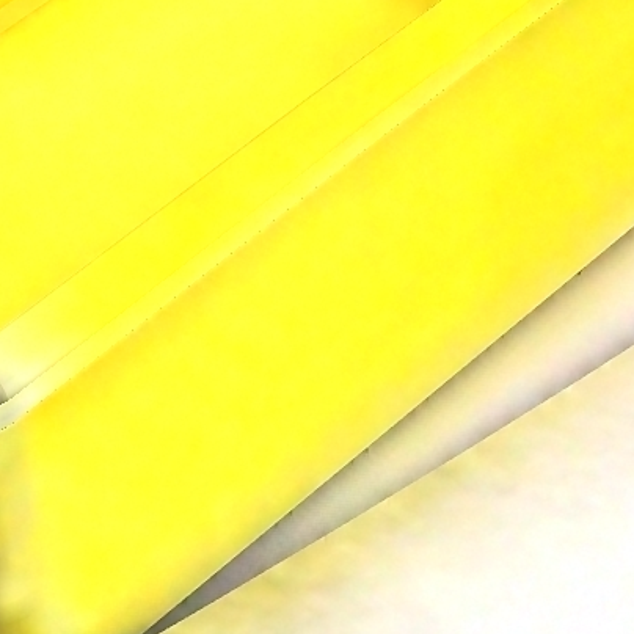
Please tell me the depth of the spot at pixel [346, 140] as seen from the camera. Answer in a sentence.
Seen from the camera, the spot at pixel [346, 140] lies at a depth of 37.0 centimetres.
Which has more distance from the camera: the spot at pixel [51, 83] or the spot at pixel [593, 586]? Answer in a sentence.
Of the spot at pixel [593, 586] and the spot at pixel [51, 83], the camera is farther from the spot at pixel [51, 83].
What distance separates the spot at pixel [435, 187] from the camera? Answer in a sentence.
The spot at pixel [435, 187] appears at a camera distance of 39.9 centimetres.
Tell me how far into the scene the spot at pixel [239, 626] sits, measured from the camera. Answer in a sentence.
In this image, the depth of the spot at pixel [239, 626] is roughly 38.0 centimetres.
